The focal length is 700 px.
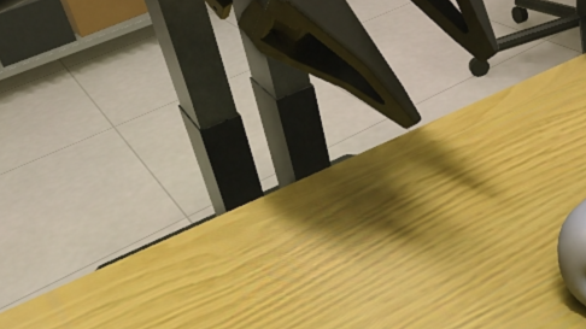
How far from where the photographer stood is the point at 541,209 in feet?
1.123

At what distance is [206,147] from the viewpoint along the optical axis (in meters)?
0.792

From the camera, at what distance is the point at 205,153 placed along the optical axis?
0.804m

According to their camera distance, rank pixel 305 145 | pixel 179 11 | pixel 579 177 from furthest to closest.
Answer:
1. pixel 305 145
2. pixel 179 11
3. pixel 579 177

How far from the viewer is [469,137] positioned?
40.8 cm

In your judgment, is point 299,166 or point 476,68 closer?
point 299,166

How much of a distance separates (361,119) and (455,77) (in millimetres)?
323

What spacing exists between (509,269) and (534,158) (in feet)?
0.294

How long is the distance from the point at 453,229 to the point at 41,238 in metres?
1.571

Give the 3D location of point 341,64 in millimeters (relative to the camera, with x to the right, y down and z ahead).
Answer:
(21, -43, 298)

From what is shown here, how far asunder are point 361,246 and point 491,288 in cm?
7.1

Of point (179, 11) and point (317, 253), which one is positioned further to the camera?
point (179, 11)

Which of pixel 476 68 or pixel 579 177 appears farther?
pixel 476 68

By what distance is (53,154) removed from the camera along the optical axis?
2092mm

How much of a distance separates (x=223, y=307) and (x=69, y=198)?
64.41 inches

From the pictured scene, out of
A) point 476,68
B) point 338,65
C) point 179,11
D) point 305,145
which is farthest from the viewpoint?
point 476,68

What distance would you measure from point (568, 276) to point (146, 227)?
1496 mm

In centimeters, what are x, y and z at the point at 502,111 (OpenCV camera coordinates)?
(13.0, -3.3, 42.4)

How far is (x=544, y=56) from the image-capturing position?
198.7 centimetres

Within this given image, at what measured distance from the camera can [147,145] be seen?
6.646 ft

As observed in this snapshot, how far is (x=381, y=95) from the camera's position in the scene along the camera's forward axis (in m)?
0.281

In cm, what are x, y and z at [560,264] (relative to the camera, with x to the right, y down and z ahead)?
(11.0, 4.1, 28.0)

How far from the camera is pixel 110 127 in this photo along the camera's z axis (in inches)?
85.28
